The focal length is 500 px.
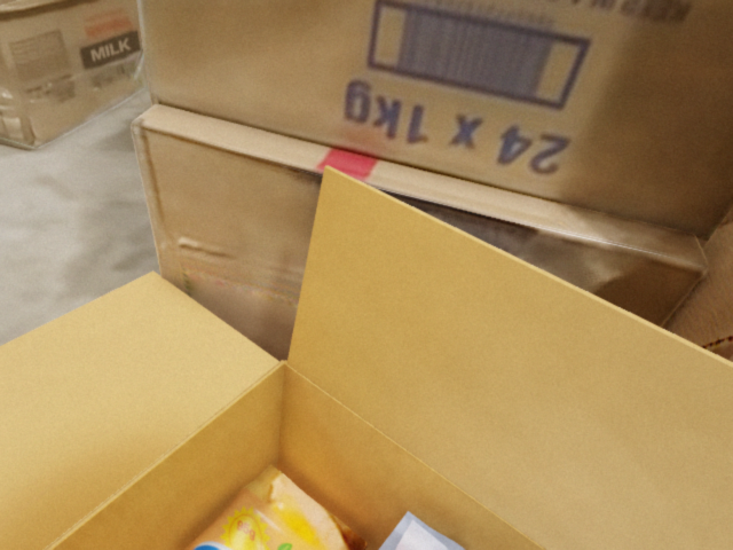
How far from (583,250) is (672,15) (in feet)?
0.353

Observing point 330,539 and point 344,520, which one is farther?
point 344,520

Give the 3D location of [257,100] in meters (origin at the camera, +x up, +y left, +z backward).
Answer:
(0.097, 0.061, -0.276)

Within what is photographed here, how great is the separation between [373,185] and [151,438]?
0.173 meters

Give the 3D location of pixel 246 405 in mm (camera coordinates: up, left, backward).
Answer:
(-75, 69, -288)

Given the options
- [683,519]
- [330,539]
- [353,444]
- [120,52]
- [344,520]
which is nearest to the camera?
[683,519]

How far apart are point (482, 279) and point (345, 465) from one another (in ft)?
0.574

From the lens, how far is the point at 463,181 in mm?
275

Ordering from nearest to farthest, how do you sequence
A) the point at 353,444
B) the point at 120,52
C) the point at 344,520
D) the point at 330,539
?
1. the point at 353,444
2. the point at 330,539
3. the point at 344,520
4. the point at 120,52

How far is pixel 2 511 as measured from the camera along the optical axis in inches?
8.61

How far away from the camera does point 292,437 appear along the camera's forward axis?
34.6 centimetres

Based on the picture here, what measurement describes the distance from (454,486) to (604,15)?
23.1cm

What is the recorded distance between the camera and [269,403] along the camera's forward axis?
12.37 inches

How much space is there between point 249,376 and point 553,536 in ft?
0.580

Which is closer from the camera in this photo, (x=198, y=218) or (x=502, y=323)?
(x=502, y=323)

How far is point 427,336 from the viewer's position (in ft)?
0.768

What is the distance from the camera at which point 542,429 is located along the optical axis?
216 millimetres

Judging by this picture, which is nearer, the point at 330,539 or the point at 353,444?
the point at 353,444

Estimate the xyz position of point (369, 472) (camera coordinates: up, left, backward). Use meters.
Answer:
(-0.121, -0.002, -0.304)

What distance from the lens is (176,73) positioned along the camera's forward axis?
27.7 cm

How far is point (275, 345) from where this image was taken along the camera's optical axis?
1.208 feet

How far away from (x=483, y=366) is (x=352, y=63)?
0.530 feet

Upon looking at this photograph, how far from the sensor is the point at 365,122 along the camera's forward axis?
0.881 ft
